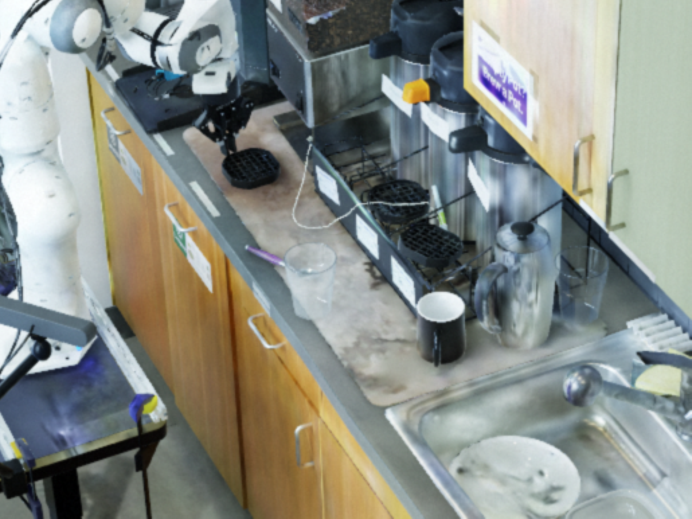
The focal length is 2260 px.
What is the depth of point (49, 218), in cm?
383.3
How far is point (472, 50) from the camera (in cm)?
366.7
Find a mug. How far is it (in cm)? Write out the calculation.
Pixel: (444, 308)
Edges: (441, 292), (441, 364)
Size in the image = 364 - 292 = 72 px
Real size ≈ 12.5 cm
Distance from the camera = focal length × real size / size in the image = 2260 × 12.5 / 72 = 392.4 cm
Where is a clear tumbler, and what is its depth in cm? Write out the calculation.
Pixel: (582, 303)
Edges: (581, 246), (581, 325)
Size in the image = 325 - 246 = 79 px
Real size ≈ 13.7 cm
Distance from the camera = focal length × real size / size in the image = 2260 × 13.7 / 79 = 391.9 cm
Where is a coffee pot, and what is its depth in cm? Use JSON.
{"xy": [522, 283], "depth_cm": 381.1}
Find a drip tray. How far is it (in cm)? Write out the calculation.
Pixel: (410, 252)
Edges: (401, 232), (457, 258)
Size in the image = √((457 - 401)² + (258 - 232)²) = 62 px
Real size ≈ 11.0 cm
Distance from the camera = focal length × real size / size in the image = 2260 × 11.0 / 62 = 401.0 cm
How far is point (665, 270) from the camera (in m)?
3.254
